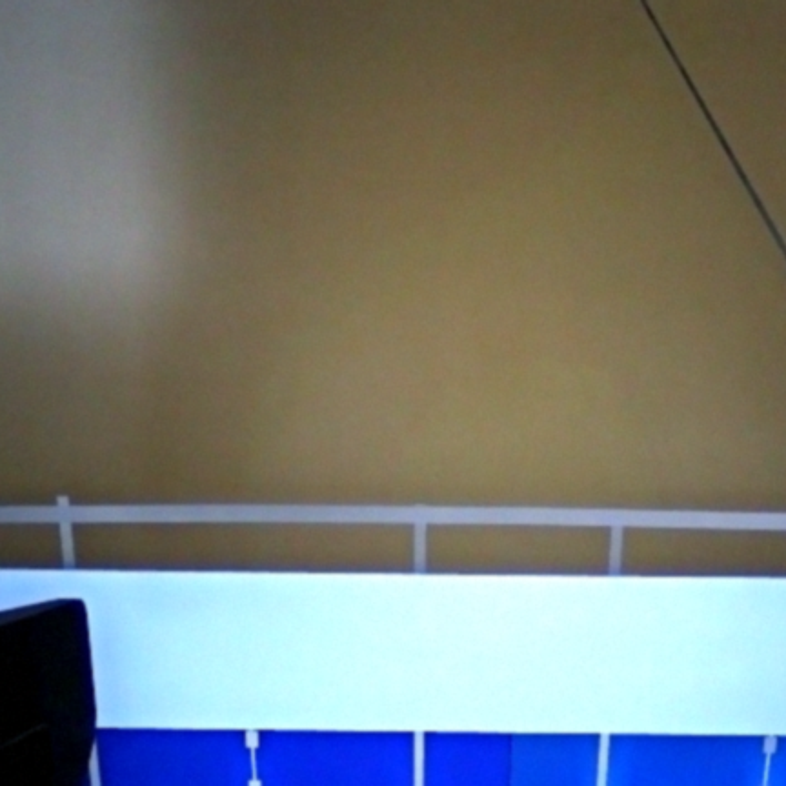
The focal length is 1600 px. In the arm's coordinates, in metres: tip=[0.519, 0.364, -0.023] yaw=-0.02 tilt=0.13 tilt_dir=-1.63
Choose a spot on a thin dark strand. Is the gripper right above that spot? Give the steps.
Thin dark strand: at (732, 157)
Spot straight below the gripper: (524, 593)
Offset right in the picture ≈ 0.018 m
Offset up in the picture ≈ 0.046 m
Picture right, in the arm's axes = (cos(yaw), sin(yaw)) = (cos(-0.02), sin(-0.02)) = (1.000, -0.020)
Picture up, in the arm's axes = (-sin(yaw), cos(yaw)) = (0.020, 1.000)
Move = offset right * picture right + offset up * picture up = 0.018 * (1.000, -0.020) + 0.046 * (0.020, 1.000) = (0.019, 0.046) m
Target = tip + move = (0.519, 0.364) + (0.019, 0.046) = (0.538, 0.410) m
Distance to move = sqrt(0.019^2 + 0.046^2) = 0.050 m
Lined up (within 0.02 m)? 0.050 >= 0.02, so no
